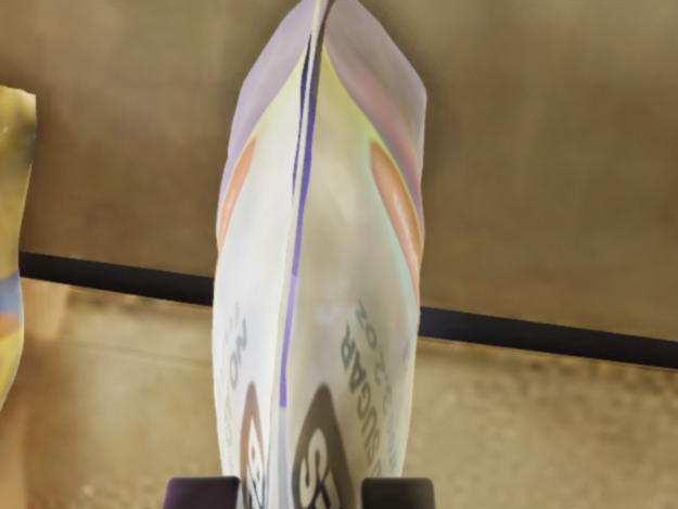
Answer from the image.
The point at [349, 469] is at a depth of 11.1cm.
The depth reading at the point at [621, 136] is 18.8cm.
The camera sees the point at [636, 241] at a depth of 19.7cm.
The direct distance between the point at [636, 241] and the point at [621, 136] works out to 2.1cm.
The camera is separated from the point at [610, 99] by 18.5cm.
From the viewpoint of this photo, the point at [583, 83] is 18.5cm away.
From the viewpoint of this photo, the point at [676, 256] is 19.7cm away.
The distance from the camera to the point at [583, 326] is 20.9cm.
